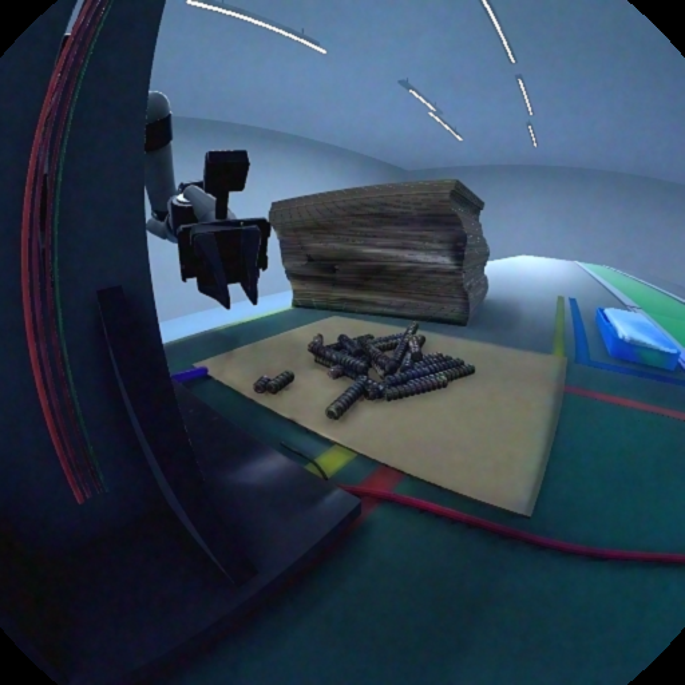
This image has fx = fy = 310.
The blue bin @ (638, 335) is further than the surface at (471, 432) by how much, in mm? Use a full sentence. The range offset of the blue bin @ (638, 335) beyond the surface at (471, 432) is 70 mm.
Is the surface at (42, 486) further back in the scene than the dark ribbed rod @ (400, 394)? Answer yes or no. No.
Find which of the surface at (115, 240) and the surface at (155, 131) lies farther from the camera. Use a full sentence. Depth comparison of the surface at (115, 240) and the surface at (155, 131): the farther is the surface at (155, 131).
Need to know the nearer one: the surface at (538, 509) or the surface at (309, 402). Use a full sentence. When the surface at (538, 509) and the surface at (309, 402) are compared by distance to the camera, the closer is the surface at (538, 509).
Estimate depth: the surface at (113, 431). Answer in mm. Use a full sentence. The depth at the surface at (113, 431) is 93 mm.
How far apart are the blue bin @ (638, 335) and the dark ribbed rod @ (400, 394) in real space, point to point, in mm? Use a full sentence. The blue bin @ (638, 335) and the dark ribbed rod @ (400, 394) sit about 326 mm from each other.
